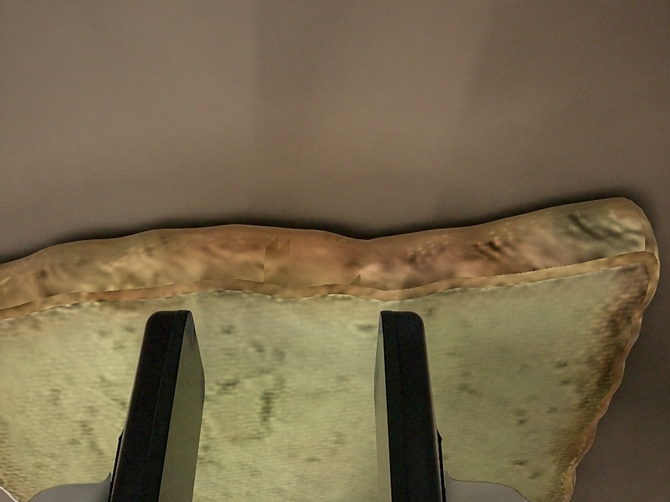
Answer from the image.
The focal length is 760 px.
* **distance pixel (106, 92) to pixel (131, 418) (millimeters):** 56
* **camera range to pixel (375, 206) (millimeters):** 145
* **depth reading for pixel (320, 408) (millimeters):** 160
* **pixel (131, 418) camera range (millimeters):** 102
* **depth of pixel (528, 64) (millimeters):** 124
* **pixel (190, 330) depth from viewpoint (millimeters):** 116
